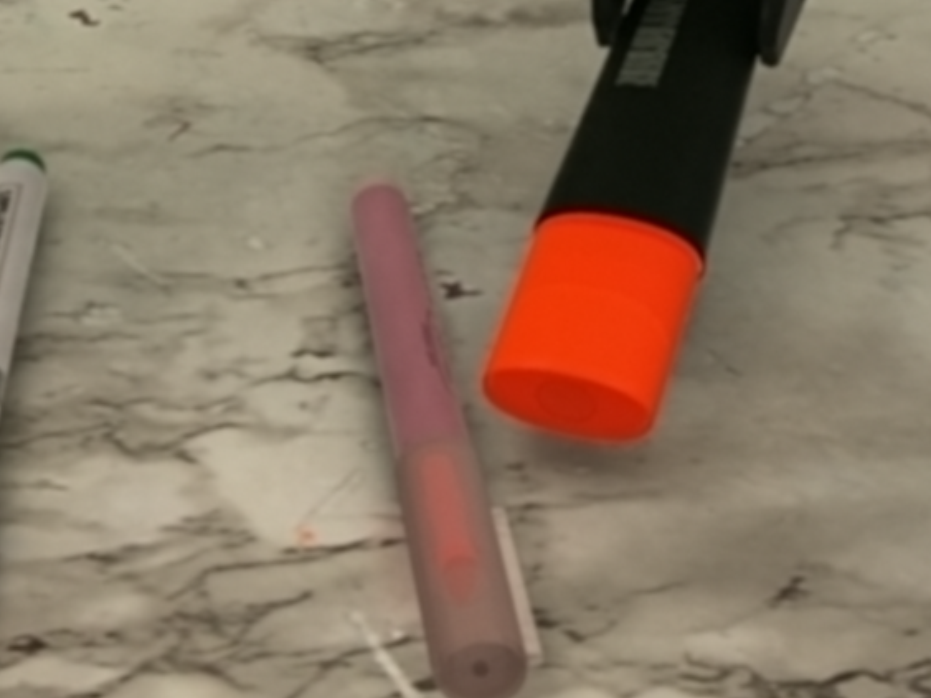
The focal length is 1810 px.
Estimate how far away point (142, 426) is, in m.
0.282
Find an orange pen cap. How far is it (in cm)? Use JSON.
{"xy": [580, 382], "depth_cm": 25.7}
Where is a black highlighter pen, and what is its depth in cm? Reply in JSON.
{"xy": [669, 91], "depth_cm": 30.1}
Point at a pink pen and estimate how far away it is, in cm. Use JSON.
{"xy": [431, 390], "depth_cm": 26.8}
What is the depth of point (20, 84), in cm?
38.7
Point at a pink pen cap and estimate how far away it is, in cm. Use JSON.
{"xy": [456, 621], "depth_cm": 22.5}
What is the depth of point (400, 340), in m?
0.280
